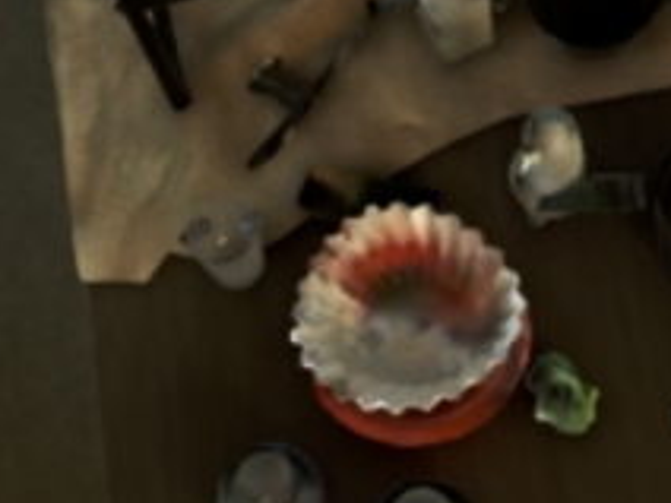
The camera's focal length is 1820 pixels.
The distance from the camera to the small cup located at (213, 229) comes out to 1.3m.
In this image, the depth of the spot at (485, 105) is roughly 1.3m.
The scene depth at the fluted bowl located at (371, 336) is 1.2m.
In the depth comparison of the spot at (609, 327) and the spot at (49, 438), the closer one is the spot at (609, 327).
The Euclidean distance from the spot at (476, 112) to the fluted bowl located at (371, 336) measures 0.2m.
From the look of it, the spot at (207, 460) is 1.2m from the camera.
